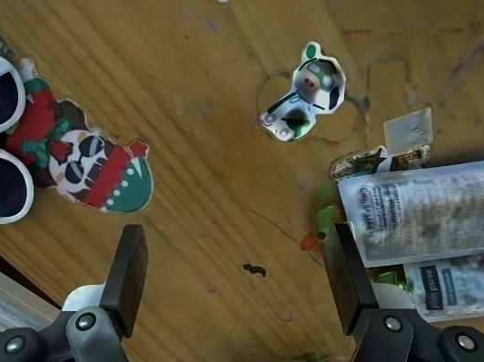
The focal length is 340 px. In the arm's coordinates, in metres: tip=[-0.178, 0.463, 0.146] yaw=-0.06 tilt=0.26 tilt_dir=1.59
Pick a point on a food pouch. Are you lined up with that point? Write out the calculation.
Food pouch: at (419, 210)
Spot straight below the gripper: (235, 149)
Offset right in the picture ≈ 0.128 m
Offset up in the picture ≈ -0.036 m
Picture right, in the arm's axes = (cos(yaw), sin(yaw)) = (cos(-0.06), sin(-0.06)) = (0.998, -0.060)
Picture up, in the arm's axes = (-sin(yaw), cos(yaw)) = (0.060, 0.998)
Move = offset right * picture right + offset up * picture up = 0.128 * (0.998, -0.060) + (-0.036) * (0.060, 0.998) = (0.126, -0.044) m
Goal = tip + move = (-0.178, 0.463) + (0.126, -0.044) = (-0.052, 0.419) m
Distance to move = sqrt(0.126^2 + (-0.044)^2) = 0.133 m
Lined up (within 0.02 m)? 0.133 >= 0.02, so no
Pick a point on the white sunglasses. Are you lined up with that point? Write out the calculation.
White sunglasses: at (4, 184)
Spot straight below the gripper: (235, 149)
Offset right in the picture ≈ -0.164 m
Offset up in the picture ≈ -0.024 m
Picture right, in the arm's axes = (cos(yaw), sin(yaw)) = (cos(-0.06), sin(-0.06)) = (0.998, -0.060)
Picture up, in the arm's axes = (-sin(yaw), cos(yaw)) = (0.060, 0.998)
Move = offset right * picture right + offset up * picture up = -0.164 * (0.998, -0.060) + (-0.024) * (0.060, 0.998) = (-0.165, -0.014) m
Goal = tip + move = (-0.178, 0.463) + (-0.165, -0.014) = (-0.343, 0.449) m
Distance to move = sqrt((-0.165)^2 + (-0.014)^2) = 0.166 m
Lined up (within 0.02 m)? 0.166 >= 0.02, so no
